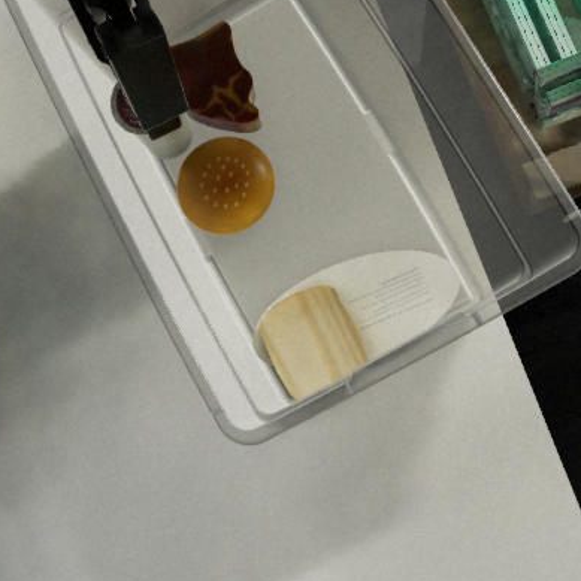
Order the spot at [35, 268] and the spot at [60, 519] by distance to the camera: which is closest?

The spot at [60, 519]

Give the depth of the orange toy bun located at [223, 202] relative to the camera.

403 millimeters

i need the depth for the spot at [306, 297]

381 millimeters

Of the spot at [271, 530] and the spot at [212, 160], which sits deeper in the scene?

The spot at [212, 160]

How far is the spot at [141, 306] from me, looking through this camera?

412 millimeters

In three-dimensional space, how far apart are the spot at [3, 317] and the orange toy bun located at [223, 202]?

188 millimeters

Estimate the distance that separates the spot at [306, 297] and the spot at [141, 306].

123 millimeters

